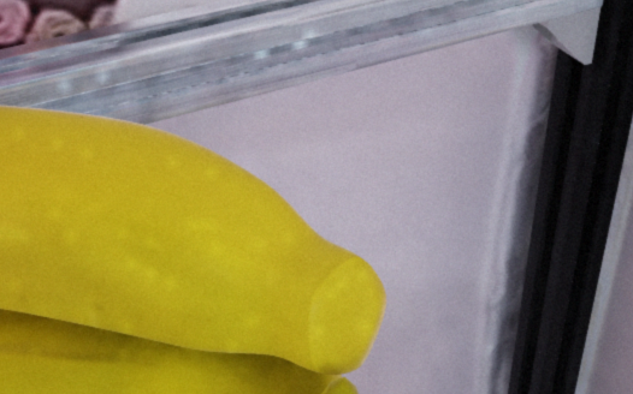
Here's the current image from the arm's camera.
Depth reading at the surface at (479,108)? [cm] 48.7 centimetres
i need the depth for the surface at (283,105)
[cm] 43.2 centimetres
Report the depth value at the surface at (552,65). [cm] 49.2 centimetres
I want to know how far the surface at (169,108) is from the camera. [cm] 34.8 centimetres
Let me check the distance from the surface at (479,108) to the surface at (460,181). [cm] 4.8 centimetres
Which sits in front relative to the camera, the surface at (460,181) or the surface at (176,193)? The surface at (176,193)
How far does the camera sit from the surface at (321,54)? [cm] 36.5 centimetres
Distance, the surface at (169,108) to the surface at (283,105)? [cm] 9.4 centimetres
